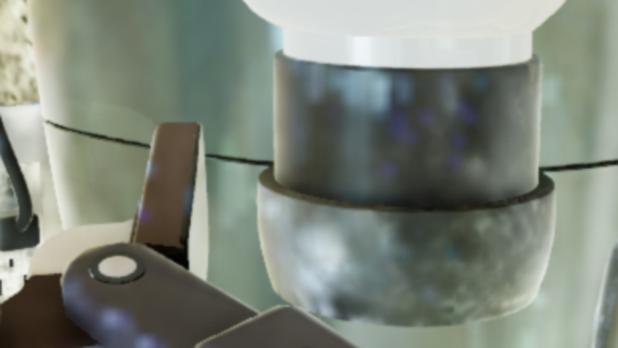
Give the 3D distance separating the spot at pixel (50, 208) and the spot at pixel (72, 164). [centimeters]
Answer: 14.0
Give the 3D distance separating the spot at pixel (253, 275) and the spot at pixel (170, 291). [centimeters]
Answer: 20.9
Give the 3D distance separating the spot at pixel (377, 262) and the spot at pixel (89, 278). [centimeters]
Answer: 6.7
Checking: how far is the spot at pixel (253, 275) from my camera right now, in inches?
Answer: 12.4
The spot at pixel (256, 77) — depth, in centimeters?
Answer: 29.4
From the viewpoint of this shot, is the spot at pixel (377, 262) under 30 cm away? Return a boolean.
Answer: True
